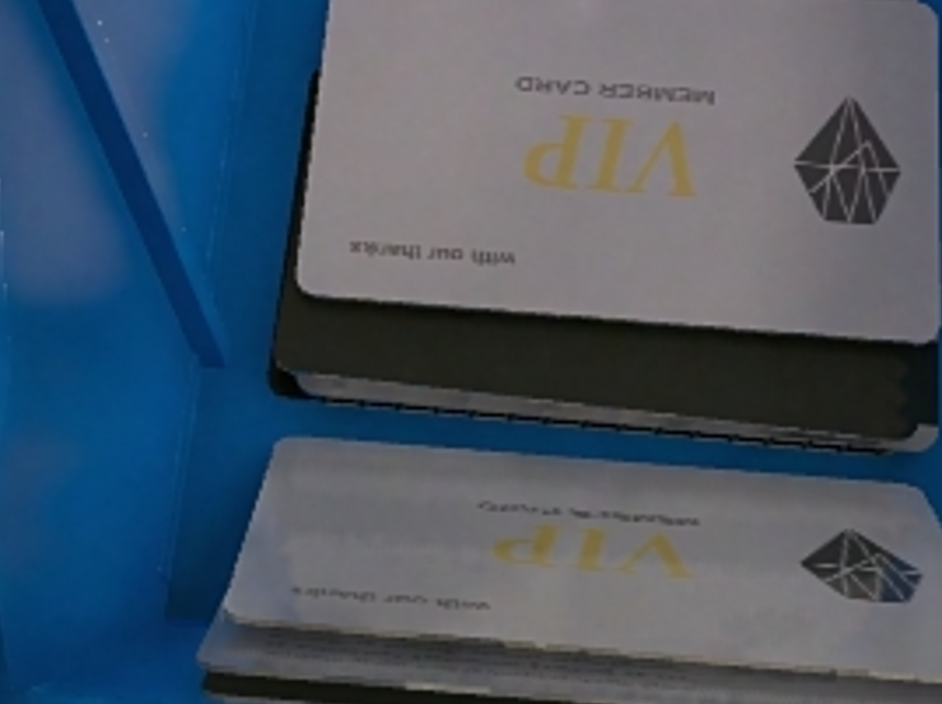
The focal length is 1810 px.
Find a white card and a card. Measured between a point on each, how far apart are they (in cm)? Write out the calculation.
White card: pixel (334, 523), depth ≈ 22.0 cm
Card: pixel (586, 215), depth ≈ 24.6 cm
Gap across the image ≈ 5.5 cm
Depth gap = 24.6 - 22.0 = 2.6 cm
Straight-line distance = sqrt(gap across the image^2 + depth gap^2) = sqrt(5.5^2 + 2.6^2) = 6.1 cm
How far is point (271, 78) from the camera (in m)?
0.27
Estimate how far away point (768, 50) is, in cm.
25.4
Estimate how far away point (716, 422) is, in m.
0.24
